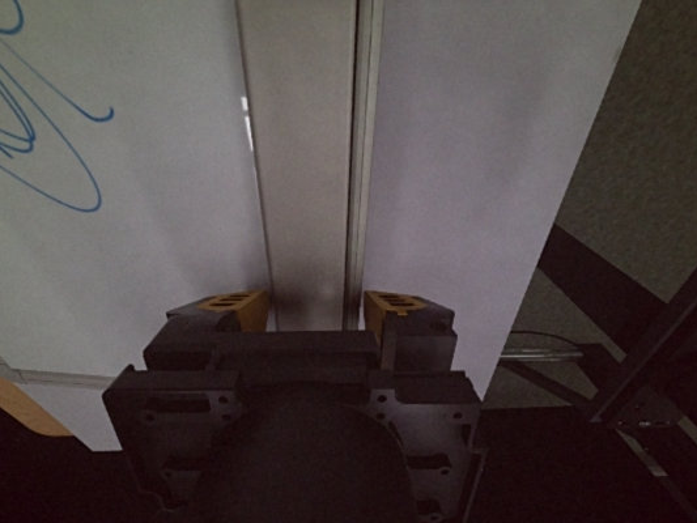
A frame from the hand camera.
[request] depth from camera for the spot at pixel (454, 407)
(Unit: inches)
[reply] About 3.0in.
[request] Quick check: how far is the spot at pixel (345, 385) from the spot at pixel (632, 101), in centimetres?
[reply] That's roughly 99.8cm.
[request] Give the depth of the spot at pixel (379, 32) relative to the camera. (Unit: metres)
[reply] Roughly 0.100m.
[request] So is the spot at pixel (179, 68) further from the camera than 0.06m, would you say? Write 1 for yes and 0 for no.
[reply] 1
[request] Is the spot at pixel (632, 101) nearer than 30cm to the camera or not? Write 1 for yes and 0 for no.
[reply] 0
